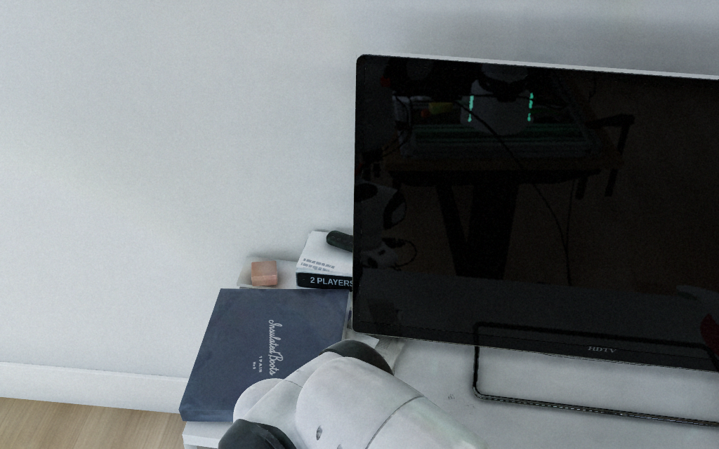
The camera sees the box at (303, 283) at a depth of 1.51 m.
A string stretched from the point at (553, 247) to the box at (303, 283) would measure 0.52 m.
Between the point at (188, 227) and the television at (531, 248), the distance is 0.77 m.
From the lens, the television at (531, 248) is about 1.25 m away.
The camera depth at the point at (553, 247) is 1.25 m.
A string stretched from the point at (144, 195) to the point at (498, 398) would measure 0.85 m.
The range offset of the point at (144, 195) beyond the point at (434, 180) is 0.38 m.
